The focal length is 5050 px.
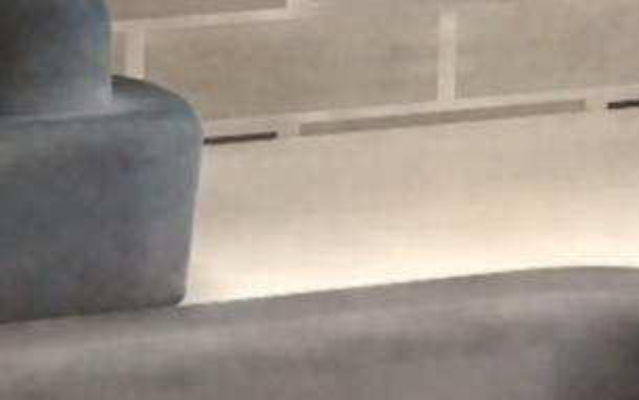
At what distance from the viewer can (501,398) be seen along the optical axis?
0.572 metres

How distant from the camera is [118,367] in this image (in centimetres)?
55.1

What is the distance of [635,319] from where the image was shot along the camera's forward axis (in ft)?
1.888

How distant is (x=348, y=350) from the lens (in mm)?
563

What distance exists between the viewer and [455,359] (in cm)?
56.9

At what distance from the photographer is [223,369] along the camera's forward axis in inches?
21.88
